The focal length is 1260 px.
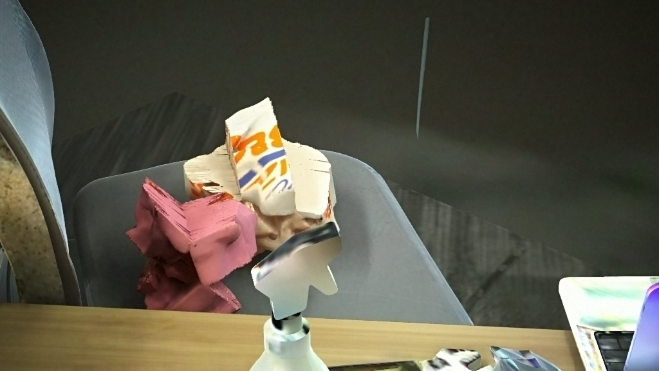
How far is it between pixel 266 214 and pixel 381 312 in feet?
0.551

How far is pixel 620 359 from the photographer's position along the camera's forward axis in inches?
42.01

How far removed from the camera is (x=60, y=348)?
1103 millimetres

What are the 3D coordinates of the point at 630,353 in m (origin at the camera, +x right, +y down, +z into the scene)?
(0.209, 0.117, 0.879)

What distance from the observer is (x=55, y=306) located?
1158mm

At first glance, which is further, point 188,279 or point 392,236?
point 392,236

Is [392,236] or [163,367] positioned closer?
[163,367]

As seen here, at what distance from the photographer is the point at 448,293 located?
145.4cm

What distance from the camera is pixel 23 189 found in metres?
1.115

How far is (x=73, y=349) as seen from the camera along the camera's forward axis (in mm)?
1102

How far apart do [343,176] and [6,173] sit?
62.7 cm

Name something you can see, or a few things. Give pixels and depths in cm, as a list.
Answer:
- pink cloth (171, 273): 134.4 cm

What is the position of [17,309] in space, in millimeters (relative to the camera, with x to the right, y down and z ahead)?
(-285, 113, 1154)

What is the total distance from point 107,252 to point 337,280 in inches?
10.92

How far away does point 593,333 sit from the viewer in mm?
1100

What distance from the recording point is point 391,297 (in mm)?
1424

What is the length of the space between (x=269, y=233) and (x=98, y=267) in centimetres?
21.3

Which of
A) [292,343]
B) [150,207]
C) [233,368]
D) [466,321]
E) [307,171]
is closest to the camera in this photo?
[292,343]
